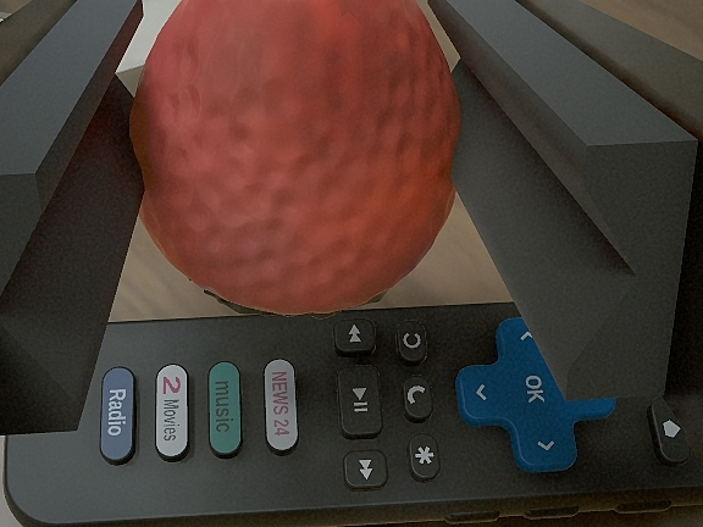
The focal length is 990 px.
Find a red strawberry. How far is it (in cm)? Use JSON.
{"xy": [263, 211], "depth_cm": 10.9}
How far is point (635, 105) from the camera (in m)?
0.074
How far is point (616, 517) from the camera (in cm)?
19.2
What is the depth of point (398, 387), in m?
0.184
